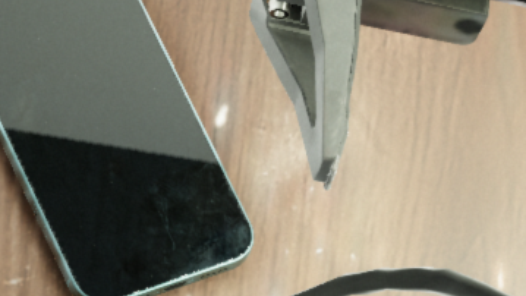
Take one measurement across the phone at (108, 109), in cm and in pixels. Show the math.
True size ≈ 7.2 cm
Edge pixels: (7, 157), (178, 77)
Size in the image = √((178 − 7)² + (157 − 77)²) = 189 px
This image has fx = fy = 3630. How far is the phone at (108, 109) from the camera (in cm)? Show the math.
Depth = focal length × true size / size in the image = 3630 × 7.2 / 189 = 138.3 cm
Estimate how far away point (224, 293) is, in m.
1.300
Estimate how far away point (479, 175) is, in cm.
134.6
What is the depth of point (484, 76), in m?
1.368
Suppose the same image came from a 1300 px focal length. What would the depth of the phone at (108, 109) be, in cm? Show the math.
Depth = focal length × true size / size in the image = 1300 × 7.2 / 189 = 49.5 cm
